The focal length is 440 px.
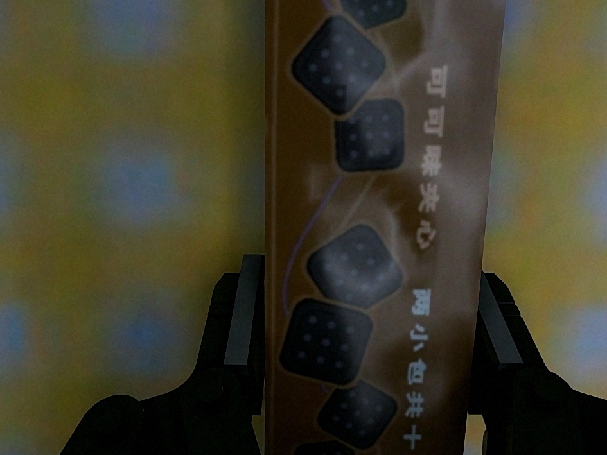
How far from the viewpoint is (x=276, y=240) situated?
0.10 meters

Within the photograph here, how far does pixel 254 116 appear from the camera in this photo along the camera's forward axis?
0.477 ft

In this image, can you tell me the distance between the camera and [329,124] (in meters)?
0.09

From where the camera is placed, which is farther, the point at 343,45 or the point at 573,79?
the point at 573,79

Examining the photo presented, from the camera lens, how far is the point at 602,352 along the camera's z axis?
16.2 centimetres

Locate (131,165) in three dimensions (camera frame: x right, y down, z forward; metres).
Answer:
(-0.058, -0.021, 0.149)

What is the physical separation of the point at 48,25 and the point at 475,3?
0.13 meters

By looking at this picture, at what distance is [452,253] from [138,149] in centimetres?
10.6

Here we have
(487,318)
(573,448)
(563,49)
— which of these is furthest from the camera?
(563,49)

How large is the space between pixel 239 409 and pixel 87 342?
10.1 centimetres

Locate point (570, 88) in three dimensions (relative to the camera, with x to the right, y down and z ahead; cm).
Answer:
(8.7, -4.5, 14.3)

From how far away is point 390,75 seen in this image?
9.1 centimetres

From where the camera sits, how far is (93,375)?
0.540 feet

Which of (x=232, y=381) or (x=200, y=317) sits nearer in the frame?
(x=232, y=381)

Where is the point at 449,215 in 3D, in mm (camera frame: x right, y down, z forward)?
(32, -3, 96)

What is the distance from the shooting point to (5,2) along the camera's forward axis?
0.455 ft

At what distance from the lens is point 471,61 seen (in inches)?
3.55

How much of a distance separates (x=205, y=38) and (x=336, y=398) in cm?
11.4

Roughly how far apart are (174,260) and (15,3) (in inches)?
3.75

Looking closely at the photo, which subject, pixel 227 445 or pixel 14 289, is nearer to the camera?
pixel 227 445

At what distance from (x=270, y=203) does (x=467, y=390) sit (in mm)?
64

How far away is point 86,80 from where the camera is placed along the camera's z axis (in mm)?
143

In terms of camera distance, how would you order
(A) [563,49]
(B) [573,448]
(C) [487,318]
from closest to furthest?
(B) [573,448], (C) [487,318], (A) [563,49]
